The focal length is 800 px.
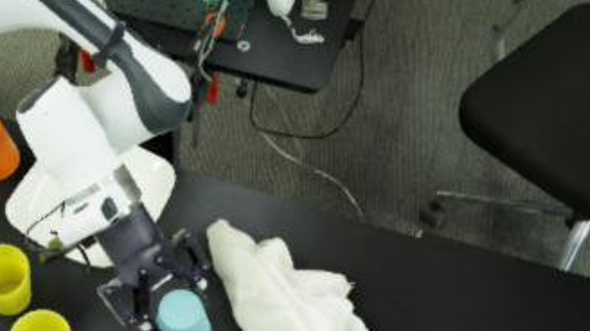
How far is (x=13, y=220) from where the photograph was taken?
1.111 metres

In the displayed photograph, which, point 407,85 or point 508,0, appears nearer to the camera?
point 407,85

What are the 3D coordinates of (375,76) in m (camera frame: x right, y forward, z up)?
(0.220, 2.313, 0.248)

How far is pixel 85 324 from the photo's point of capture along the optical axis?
105.5cm

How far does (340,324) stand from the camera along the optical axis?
3.401 feet

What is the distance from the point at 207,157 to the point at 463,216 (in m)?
0.665

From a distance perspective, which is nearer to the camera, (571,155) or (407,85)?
(571,155)

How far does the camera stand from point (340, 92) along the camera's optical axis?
7.444ft

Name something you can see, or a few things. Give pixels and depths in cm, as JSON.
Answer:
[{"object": "white towel", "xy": [321, 315], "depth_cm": 103.2}, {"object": "blue cup", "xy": [177, 313], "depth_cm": 98.8}]

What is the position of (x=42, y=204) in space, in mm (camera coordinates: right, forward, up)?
(-371, 1146, -56)

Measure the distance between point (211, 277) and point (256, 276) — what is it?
4.08 inches

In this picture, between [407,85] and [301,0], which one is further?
[407,85]

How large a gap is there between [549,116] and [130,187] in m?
0.945

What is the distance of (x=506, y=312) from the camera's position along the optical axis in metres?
1.136

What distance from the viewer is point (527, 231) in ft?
6.823

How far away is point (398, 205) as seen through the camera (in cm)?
208.2

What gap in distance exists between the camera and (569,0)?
2.547 metres

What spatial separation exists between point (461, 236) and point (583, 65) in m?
0.550
